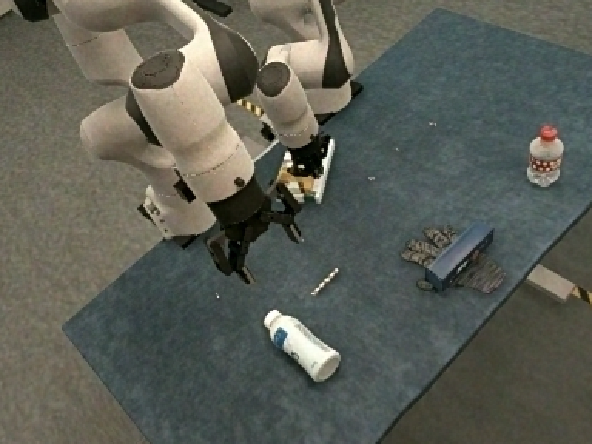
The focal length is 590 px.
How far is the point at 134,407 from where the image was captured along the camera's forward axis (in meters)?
1.201

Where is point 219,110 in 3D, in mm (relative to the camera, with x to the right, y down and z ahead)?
(-91, -133, 693)

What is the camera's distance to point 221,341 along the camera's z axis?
1253mm

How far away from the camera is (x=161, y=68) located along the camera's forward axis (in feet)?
2.146

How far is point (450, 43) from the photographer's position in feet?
5.507

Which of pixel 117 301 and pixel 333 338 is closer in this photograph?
pixel 333 338

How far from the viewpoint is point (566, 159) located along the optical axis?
1.353 metres

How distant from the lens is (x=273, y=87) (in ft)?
3.567

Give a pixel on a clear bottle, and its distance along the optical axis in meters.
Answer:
[538,171], 1.284 meters

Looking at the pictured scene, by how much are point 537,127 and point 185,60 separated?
3.414ft

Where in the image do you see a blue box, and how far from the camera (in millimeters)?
(455, 264), 1187 millimeters

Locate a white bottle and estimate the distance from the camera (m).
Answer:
(327, 363), 1.118 m

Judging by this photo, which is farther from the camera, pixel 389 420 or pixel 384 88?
pixel 384 88

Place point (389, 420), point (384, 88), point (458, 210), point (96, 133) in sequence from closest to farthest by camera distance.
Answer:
point (389, 420), point (96, 133), point (458, 210), point (384, 88)

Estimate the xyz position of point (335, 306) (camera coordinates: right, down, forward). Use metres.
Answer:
(0.082, 0.178, 1.249)

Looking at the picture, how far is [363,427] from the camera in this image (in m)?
1.085

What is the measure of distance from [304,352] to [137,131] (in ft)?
1.807

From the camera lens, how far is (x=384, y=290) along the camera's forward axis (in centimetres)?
124.7

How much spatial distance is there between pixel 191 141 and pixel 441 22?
129.8 centimetres

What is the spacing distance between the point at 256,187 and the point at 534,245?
72.5cm
